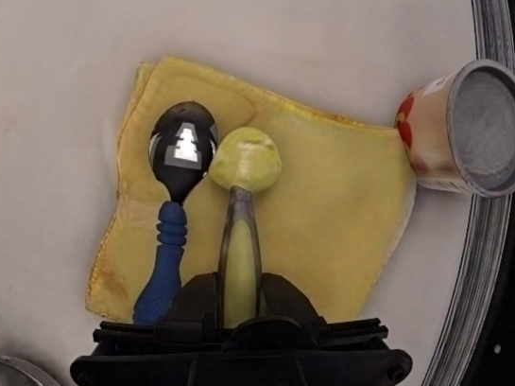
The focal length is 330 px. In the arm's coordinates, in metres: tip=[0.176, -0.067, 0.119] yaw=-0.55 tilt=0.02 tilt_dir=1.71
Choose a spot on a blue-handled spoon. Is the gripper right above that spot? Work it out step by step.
Blue-handled spoon: pixel (180, 170)
Where the gripper would land: (238, 280)
Gap right in the image ~ -0.027 m
Gap up in the image ~ 0.058 m
Image right, in the arm's axes = (cos(yaw), sin(yaw)) = (cos(-0.55), sin(-0.55)) = (0.853, -0.523)
Image up, in the arm's axes = (-sin(yaw), cos(yaw)) = (0.523, 0.853)
Move = gap right * image right + gap up * image up = -0.027 * (0.853, -0.523) + 0.058 * (0.523, 0.853) = (0.007, 0.064) m
Target = tip + move = (0.176, -0.067) + (0.007, 0.064) = (0.183, -0.003) m
Length of the move = sqrt(0.007**2 + 0.064**2) = 0.064 m
Lined up (within 0.02 m)? 0.064 >= 0.02, so no
